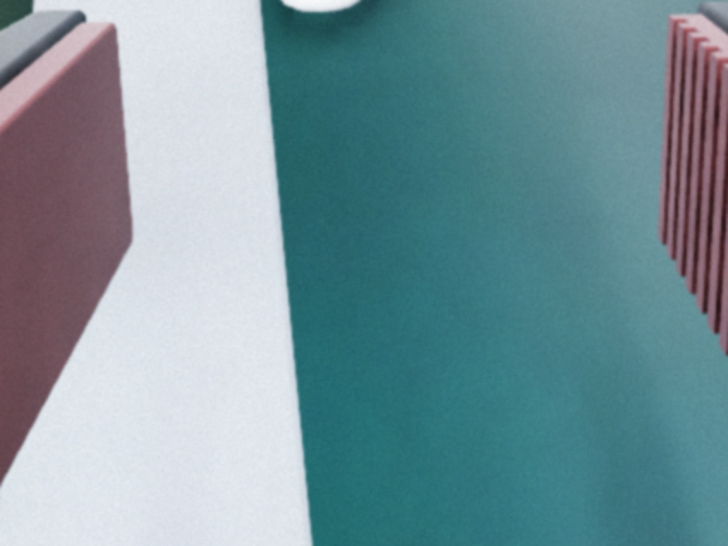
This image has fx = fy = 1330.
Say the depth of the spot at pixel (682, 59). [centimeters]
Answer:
Roughly 11.3 cm
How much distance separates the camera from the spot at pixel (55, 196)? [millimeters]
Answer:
Roughly 98 mm
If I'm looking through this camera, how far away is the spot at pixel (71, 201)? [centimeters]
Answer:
Roughly 10.3 cm
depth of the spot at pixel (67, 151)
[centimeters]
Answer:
Roughly 10.2 cm
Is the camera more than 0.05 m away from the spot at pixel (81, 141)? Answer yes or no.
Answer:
Yes
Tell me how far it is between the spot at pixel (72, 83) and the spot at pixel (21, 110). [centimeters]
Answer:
Roughly 1.4 cm
